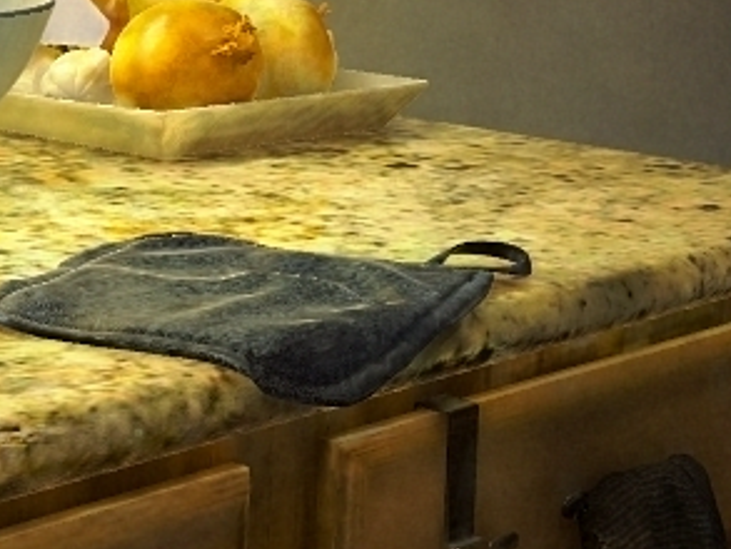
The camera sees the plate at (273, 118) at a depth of 1.47 meters.
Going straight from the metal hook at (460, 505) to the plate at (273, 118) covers 0.46 meters.
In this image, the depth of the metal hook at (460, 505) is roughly 1.08 meters.
